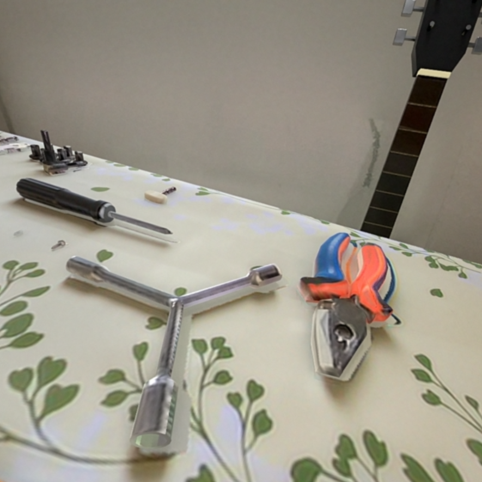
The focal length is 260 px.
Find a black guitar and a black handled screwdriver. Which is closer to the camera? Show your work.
Black guitar: pixel (438, 33), depth ~ 36.9 cm
Black handled screwdriver: pixel (37, 189), depth ~ 20.6 cm
Comparison: 20.6 < 36.9
Closer: black handled screwdriver
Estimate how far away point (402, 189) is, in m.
0.42
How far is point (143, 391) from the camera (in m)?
0.10
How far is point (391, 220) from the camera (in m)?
0.44
